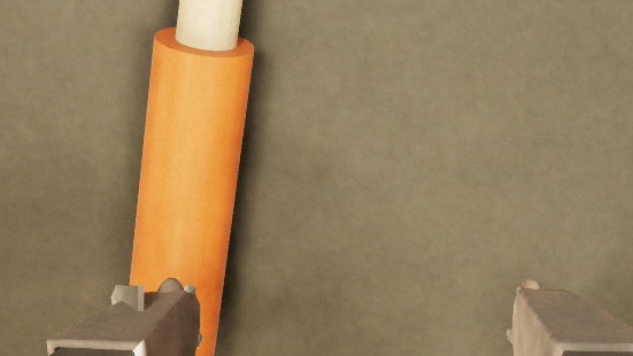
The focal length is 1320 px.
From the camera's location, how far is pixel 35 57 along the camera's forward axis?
0.919 ft

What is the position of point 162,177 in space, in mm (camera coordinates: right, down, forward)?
(-31, 0, 267)

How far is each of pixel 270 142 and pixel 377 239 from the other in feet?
0.105

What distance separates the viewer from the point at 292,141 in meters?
0.283

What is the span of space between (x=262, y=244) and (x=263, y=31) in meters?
0.048

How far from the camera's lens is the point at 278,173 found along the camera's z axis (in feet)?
0.939

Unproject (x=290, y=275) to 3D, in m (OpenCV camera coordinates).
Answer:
(-0.006, 0.022, 0.295)

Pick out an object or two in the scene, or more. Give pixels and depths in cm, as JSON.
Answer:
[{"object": "orange handled screwdriver", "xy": [209, 145], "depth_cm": 26.4}]

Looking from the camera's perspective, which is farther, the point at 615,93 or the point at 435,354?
the point at 435,354

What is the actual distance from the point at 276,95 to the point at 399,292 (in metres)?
0.053

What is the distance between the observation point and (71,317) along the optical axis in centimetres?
30.1

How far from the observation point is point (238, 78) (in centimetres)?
26.2

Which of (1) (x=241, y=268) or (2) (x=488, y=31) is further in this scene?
(1) (x=241, y=268)

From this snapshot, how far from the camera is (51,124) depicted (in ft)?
0.935

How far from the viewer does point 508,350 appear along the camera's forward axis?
29.8 cm

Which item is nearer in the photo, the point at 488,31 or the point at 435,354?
the point at 488,31

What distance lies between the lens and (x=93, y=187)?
0.290 m
